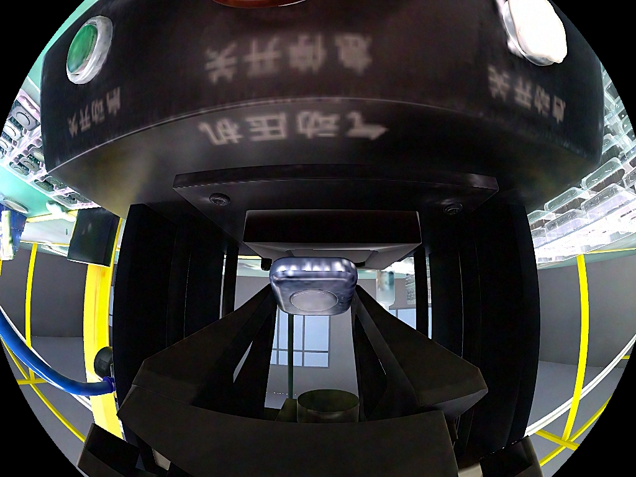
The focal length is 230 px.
- Guess how far point 364,242 is from the lens.
A: 6.1 inches
B: 3.8 inches
- B
- Give me the range from the camera to the watch case at 327,278.
A: 3.6 inches
B: 2.1 inches
- A
- Is point 334,293 farther from the camera than point 274,168, or is it the other way around?
A: point 274,168
B: point 334,293
- B
